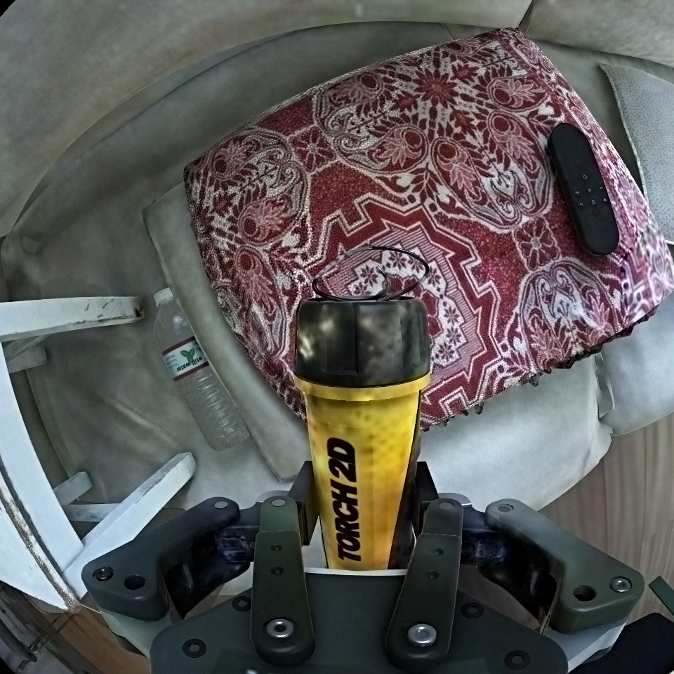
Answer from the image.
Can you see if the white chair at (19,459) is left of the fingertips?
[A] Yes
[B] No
A
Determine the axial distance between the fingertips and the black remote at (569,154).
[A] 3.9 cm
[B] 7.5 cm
B
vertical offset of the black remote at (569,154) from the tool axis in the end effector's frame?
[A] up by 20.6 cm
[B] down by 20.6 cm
A
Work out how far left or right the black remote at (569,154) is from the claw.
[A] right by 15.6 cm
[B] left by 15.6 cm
A
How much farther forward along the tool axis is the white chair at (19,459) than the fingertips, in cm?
0.6 cm
